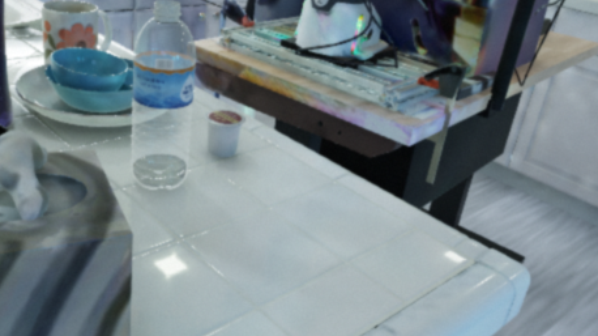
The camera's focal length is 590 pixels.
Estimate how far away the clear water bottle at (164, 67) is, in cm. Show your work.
Real size ≈ 19.3 cm
Edges: (161, 188), (166, 0)
Size in pixels = √((166 − 161)² + (188 − 0)²) = 188 px
Depth = focal length × real size / size in pixels = 590 × 19.3 / 188 = 60.6 cm
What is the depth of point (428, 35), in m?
1.34
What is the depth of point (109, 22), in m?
0.96
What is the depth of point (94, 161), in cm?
40.7
